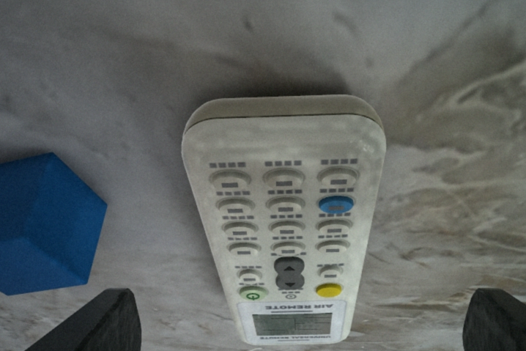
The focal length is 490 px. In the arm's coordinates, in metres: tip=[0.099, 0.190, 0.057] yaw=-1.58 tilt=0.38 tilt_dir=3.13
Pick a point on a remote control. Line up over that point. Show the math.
Remote control: pixel (315, 185)
Spot straight below the gripper: (299, 211)
Error right in the image ~ 0.003 m
Error up in the image ~ 0.011 m
Image right, in the arm's axes = (cos(yaw), sin(yaw)) = (cos(-1.58), sin(-1.58)) = (-0.009, -1.000)
Image up, in the arm's axes = (-sin(yaw), cos(yaw)) = (1.000, -0.009)
Move = error right * image right + error up * image up = 0.003 * (-0.009, -1.000) + 0.011 * (1.000, -0.009) = (0.011, -0.003) m
Goal = tip + move = (0.099, 0.190) + (0.011, -0.003) = (0.110, 0.187) m
Distance to move = sqrt(0.011**2 + (-0.003)**2) = 0.011 m
Lined up already (within 0.02 m)? 0.011 < 0.02, so yes
